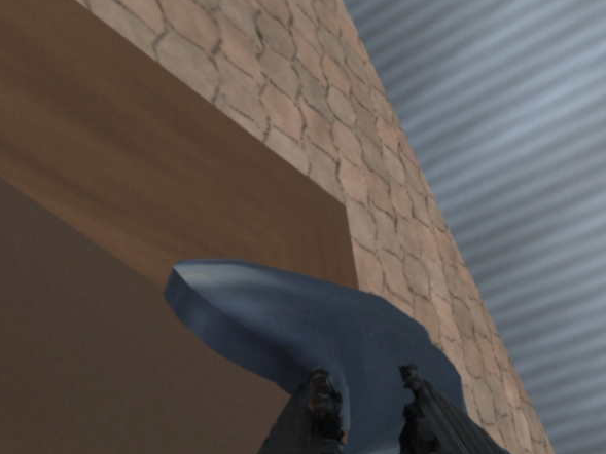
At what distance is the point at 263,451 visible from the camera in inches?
2.43

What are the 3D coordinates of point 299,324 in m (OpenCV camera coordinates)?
(0.000, 0.012, 0.084)

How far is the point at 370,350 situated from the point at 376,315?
1.7cm

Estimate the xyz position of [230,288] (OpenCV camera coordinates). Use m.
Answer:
(-0.010, 0.008, 0.097)

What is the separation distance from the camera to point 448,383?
0.274 ft

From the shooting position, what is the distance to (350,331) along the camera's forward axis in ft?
0.292

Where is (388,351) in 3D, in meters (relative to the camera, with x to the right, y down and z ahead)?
(0.010, 0.015, 0.084)

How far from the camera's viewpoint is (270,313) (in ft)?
0.290

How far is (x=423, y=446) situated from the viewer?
0.212 ft

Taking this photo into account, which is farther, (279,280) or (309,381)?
(279,280)

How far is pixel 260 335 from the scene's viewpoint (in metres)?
0.086

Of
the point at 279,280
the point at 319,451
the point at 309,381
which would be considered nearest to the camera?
the point at 319,451

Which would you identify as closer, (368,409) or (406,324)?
(368,409)

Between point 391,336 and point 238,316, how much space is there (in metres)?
0.019

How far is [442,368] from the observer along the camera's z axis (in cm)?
8.5

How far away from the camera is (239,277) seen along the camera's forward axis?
103mm

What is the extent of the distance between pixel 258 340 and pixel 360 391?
1.5 cm

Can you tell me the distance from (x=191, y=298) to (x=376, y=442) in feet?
0.120

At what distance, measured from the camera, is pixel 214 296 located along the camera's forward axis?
9.5cm

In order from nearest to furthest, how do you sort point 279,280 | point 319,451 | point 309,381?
point 319,451
point 309,381
point 279,280

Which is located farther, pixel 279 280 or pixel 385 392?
pixel 279 280
